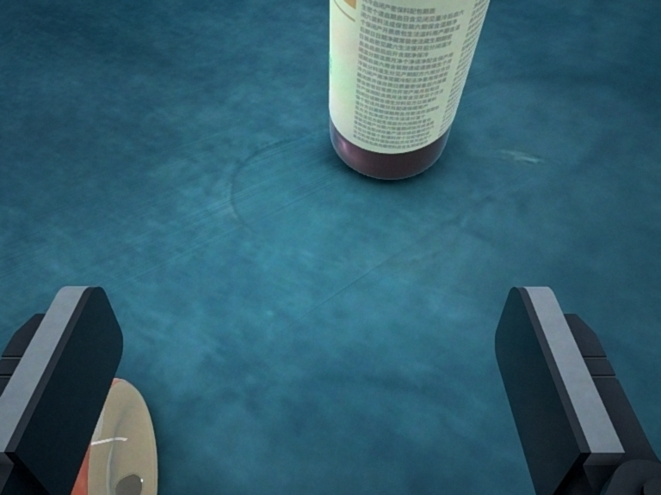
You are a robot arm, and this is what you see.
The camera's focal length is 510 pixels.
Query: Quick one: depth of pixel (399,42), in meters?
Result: 0.199 m.
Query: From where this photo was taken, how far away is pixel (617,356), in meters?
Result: 0.231 m.
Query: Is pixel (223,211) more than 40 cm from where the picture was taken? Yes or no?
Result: No.
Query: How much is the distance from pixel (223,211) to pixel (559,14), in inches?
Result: 10.6 in.
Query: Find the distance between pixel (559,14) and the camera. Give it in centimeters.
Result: 35.1 cm.
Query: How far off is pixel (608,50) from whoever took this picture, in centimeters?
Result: 33.3 cm.
